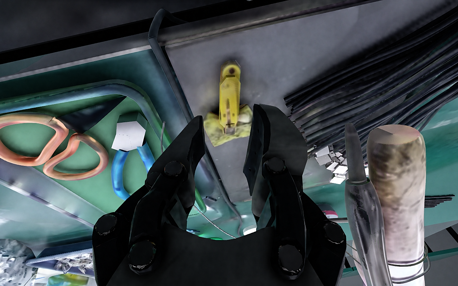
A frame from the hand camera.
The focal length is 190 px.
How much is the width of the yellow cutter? 16 millimeters.
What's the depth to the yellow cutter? 152 millimeters.
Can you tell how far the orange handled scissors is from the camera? 152 millimeters.
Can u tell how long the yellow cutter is 61 millimeters.
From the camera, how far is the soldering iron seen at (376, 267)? 94 millimeters.
